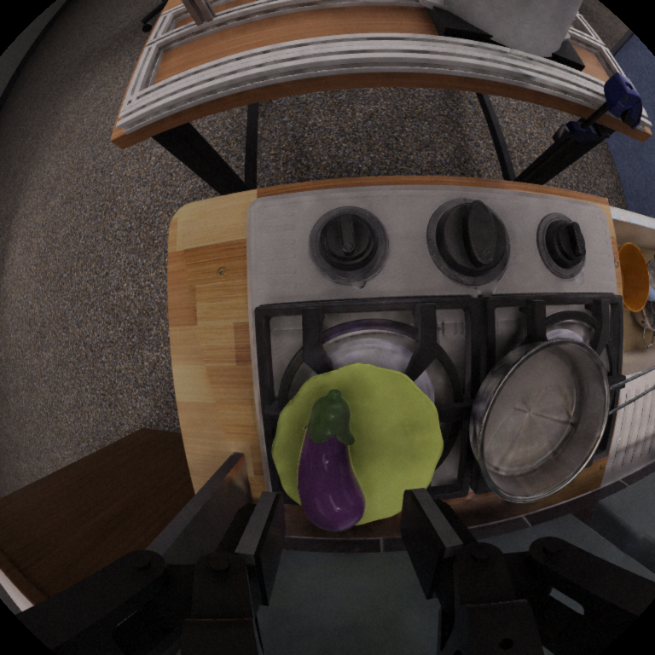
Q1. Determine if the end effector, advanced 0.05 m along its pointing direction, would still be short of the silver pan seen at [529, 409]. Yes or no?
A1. Yes.

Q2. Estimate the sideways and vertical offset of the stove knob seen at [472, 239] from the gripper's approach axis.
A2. Right 0.076 m, then up 0.119 m.

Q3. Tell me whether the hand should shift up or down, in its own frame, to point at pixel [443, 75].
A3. Up.

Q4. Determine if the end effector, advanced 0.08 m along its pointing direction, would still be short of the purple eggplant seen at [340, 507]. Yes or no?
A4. No.

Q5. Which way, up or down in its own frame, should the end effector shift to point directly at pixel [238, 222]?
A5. Up.

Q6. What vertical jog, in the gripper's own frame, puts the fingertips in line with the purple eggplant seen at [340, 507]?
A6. Down 0.018 m.

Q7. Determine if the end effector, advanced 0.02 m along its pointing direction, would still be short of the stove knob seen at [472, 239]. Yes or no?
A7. Yes.

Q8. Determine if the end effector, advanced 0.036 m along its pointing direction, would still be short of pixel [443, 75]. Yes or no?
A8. Yes.

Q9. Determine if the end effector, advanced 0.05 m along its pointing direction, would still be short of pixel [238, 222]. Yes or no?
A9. Yes.

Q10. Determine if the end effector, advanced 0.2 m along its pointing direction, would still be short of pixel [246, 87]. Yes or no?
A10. No.

